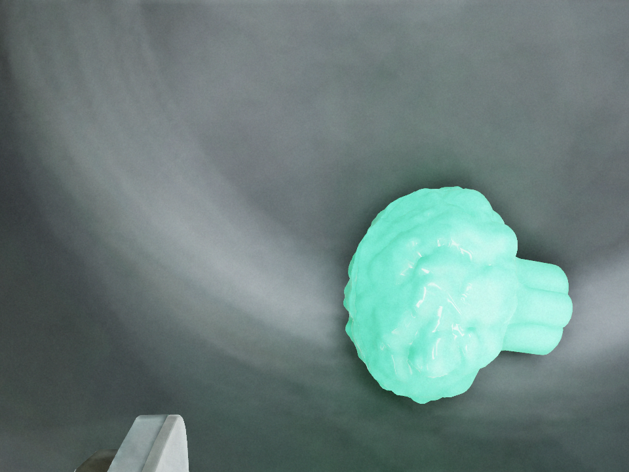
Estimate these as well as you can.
1. how far is the surface at (572,46) in front of gripper along the direction its pointing
The surface at (572,46): 9.9 centimetres.
2. Is the tool tip left of the surface at (572,46)?
yes
3. According to the camera on the gripper, do we move up or down to point at the surface at (572,46)?
Direction: up.
4. In gripper-forward terms, how far away is the surface at (568,389) from the tips?
Around 9.9 centimetres to go.
5. Along the approach direction, how far is the surface at (424,281) past the fingertips?
6.1 centimetres.
6. What's the sideways correction so the jaws line up with the surface at (568,389)?
I'd say 4.8 centimetres to the right.
